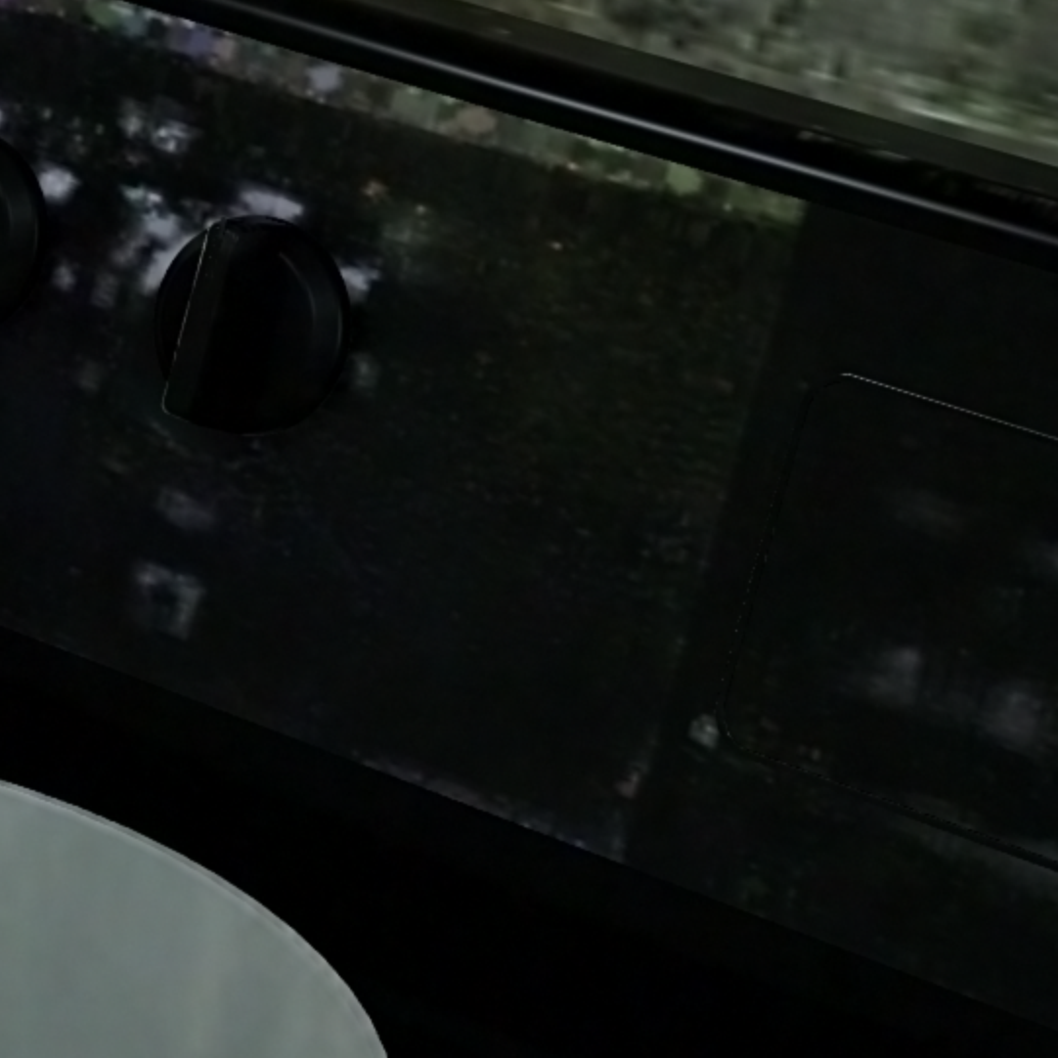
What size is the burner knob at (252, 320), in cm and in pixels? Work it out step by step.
Physical size ≈ 4.5 cm
Endpoints: (252, 215), (252, 435)
Size in pixels = 435 - 215 = 220 px
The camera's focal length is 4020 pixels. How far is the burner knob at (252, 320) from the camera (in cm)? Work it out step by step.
Depth = focal length × physical size / size in pixels = 4020 × 4.5 / 220 = 82.2 cm
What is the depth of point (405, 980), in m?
0.843
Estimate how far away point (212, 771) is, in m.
0.814
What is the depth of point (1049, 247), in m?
0.736
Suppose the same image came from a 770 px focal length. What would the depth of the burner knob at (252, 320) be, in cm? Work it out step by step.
Depth = focal length × physical size / size in pixels = 770 × 4.5 / 220 = 15.8 cm
